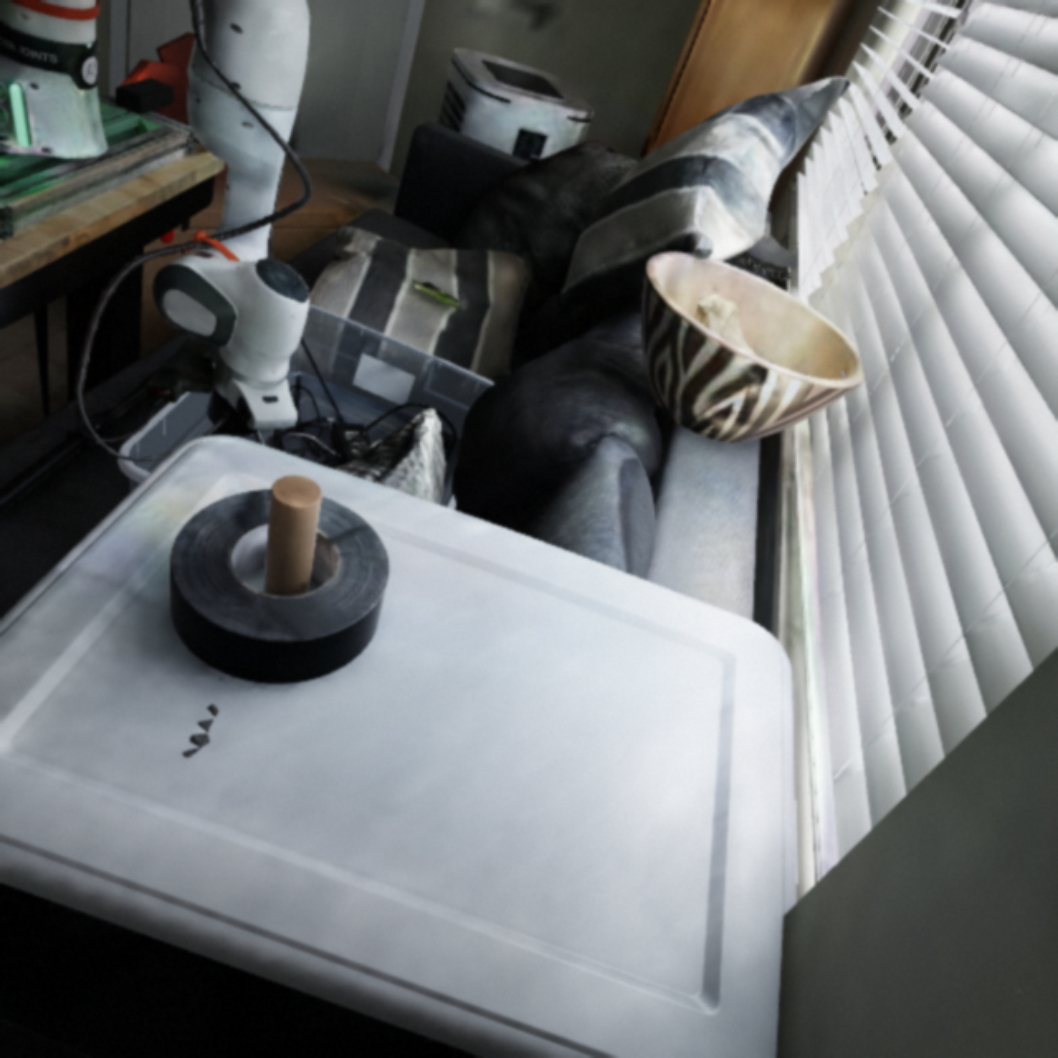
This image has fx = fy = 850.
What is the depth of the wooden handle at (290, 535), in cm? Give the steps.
Actual size ≈ 3.3 cm
Edge pixels: (268, 533), (315, 538)
Size in pixels = √((315 - 268)² + (538 - 533)²) = 47 px
Depth = focal length × actual size / size in pixels = 850 × 3.3 / 47 = 59.7 cm
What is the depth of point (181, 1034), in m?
0.740
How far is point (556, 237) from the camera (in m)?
1.770
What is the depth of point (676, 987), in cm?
51.7
